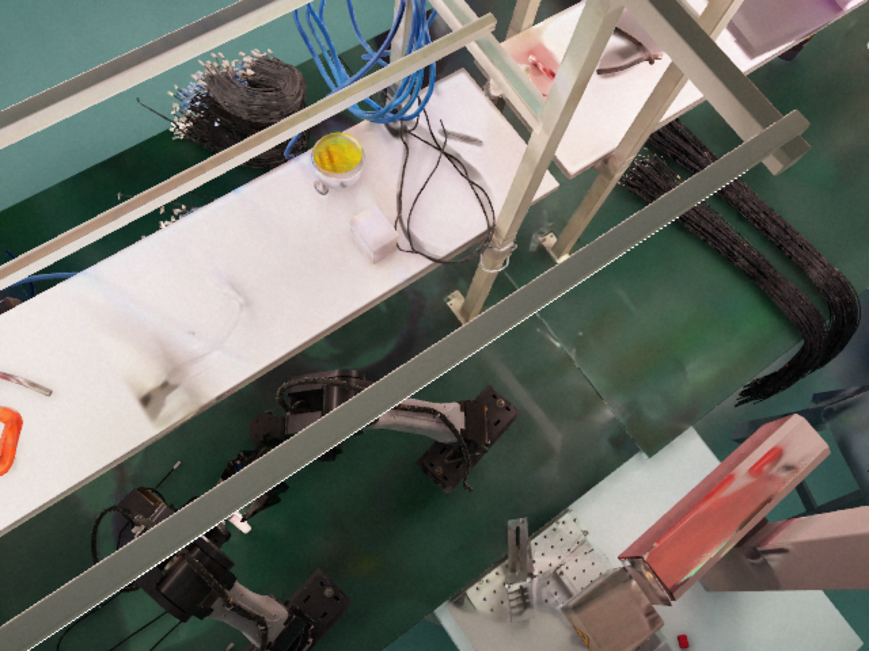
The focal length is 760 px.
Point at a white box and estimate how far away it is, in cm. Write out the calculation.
Location: (374, 227)
Edges: (359, 214), (390, 254)
Apparent size = √((390 - 359)² + (254 - 214)²) = 51 px
True size ≈ 8.2 cm
Depth = focal length · true size / apparent size = 760 · 8.2 / 51 = 122.2 cm
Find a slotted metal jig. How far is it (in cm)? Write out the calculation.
Location: (518, 593)
Edges: (514, 519), (521, 620)
Apparent size = √((521 - 514)² + (620 - 519)²) = 101 px
True size ≈ 19.4 cm
Depth = focal length · true size / apparent size = 760 · 19.4 / 101 = 146.0 cm
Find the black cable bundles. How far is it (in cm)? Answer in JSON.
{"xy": [834, 280], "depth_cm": 177.0}
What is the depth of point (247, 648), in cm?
127.4
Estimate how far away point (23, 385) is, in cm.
110.3
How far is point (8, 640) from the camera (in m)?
0.478
